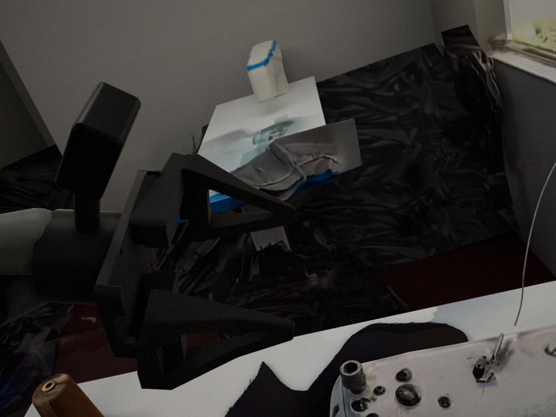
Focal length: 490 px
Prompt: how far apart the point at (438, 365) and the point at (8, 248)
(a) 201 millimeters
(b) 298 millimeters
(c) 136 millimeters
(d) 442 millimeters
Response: b

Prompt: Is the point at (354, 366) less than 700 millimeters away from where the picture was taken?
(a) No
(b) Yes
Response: b

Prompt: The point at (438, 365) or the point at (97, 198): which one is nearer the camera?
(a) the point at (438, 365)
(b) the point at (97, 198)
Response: b

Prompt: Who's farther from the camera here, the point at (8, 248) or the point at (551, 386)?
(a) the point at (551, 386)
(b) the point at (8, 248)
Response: a

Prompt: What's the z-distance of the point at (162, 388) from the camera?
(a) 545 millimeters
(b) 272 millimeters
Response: b

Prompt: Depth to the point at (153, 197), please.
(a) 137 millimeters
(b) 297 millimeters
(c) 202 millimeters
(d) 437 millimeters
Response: b

